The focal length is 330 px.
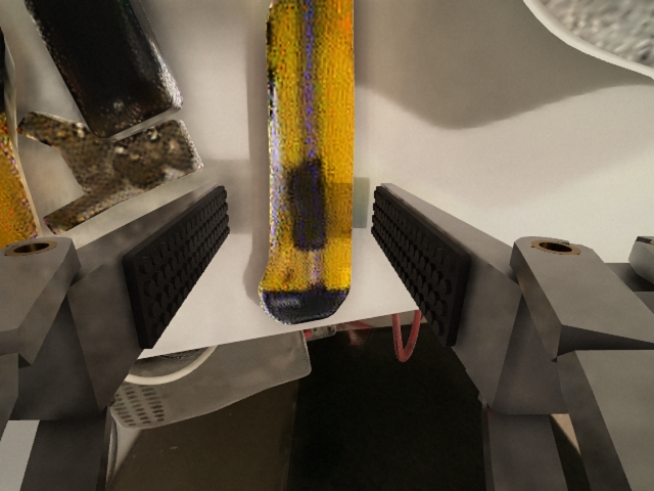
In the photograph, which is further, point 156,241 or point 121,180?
point 121,180

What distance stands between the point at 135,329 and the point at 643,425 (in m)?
0.069

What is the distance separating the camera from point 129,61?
11.1 centimetres

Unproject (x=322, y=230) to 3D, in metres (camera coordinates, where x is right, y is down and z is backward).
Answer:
(-0.002, -0.006, -0.132)

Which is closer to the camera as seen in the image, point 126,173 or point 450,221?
point 450,221

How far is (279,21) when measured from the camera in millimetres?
107

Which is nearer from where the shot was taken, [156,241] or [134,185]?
[156,241]

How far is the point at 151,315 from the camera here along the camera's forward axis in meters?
0.062

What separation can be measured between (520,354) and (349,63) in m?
0.101

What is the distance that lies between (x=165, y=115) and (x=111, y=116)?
0.018 m

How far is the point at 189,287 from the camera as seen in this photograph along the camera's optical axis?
82mm

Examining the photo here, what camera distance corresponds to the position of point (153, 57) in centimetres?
11.1

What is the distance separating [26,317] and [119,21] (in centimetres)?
12.1

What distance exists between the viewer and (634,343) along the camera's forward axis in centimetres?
2.9

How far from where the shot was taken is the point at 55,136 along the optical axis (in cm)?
12.6

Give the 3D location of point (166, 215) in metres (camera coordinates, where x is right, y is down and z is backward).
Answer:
(-0.040, -0.007, -0.078)

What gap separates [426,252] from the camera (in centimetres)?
7.7

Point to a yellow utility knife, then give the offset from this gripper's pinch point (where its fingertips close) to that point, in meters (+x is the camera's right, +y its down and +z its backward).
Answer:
(305, 196), offset (0.002, -0.004, 0.005)
